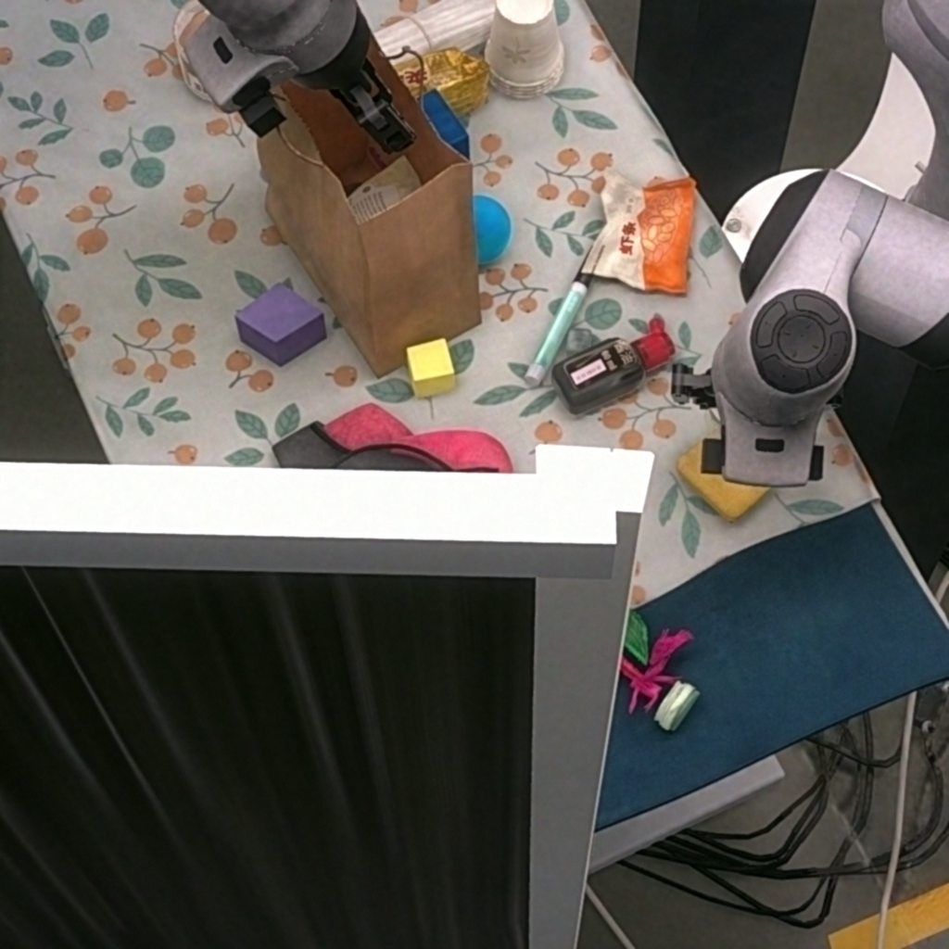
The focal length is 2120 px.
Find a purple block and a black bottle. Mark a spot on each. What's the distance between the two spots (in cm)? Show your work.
Purple block: pixel (282, 336), depth ≈ 187.0 cm
Black bottle: pixel (584, 369), depth ≈ 186.7 cm
Gap in the image plane ≈ 26.8 cm
Depth gap = 187.0 - 186.7 = 0.3 cm
Distance = √(gap in the image plane² + depth gap²) = √(26.8² + 0.3²) = 26.8 cm
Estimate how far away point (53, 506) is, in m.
0.701
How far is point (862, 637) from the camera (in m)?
1.799
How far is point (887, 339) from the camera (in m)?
1.510
